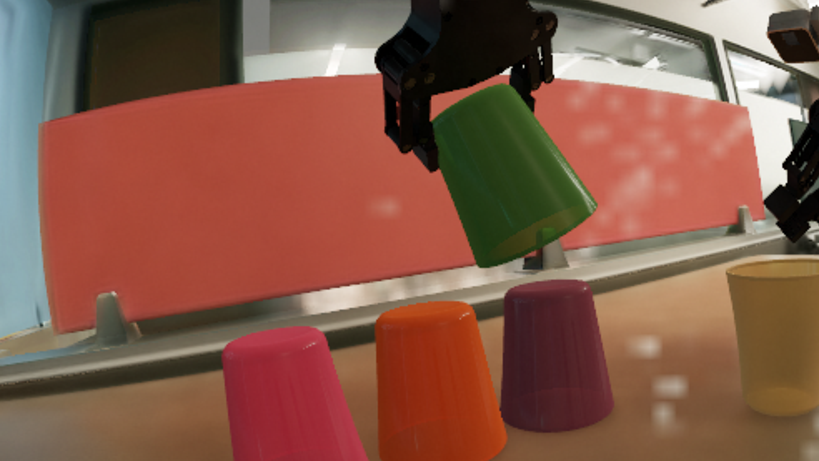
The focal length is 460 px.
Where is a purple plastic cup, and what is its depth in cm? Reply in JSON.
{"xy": [550, 391], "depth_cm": 26.0}
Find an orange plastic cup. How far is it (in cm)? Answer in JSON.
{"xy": [450, 415], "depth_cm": 23.1}
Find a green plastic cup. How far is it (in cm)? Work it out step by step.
Position in the image: (535, 180)
Edges: (467, 96), (542, 246)
Apparent size = sqrt((542 - 467)^2 + (246 - 96)^2) = 168 px
Actual size: about 8.5 cm
Distance from the camera = focal length * actual size / apparent size = 460 * 8.5 / 168 = 23.3 cm
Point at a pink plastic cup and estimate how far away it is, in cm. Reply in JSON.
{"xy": [283, 415], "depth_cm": 20.3}
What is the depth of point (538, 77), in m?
0.23
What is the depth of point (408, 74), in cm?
17.9
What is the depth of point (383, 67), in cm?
19.2
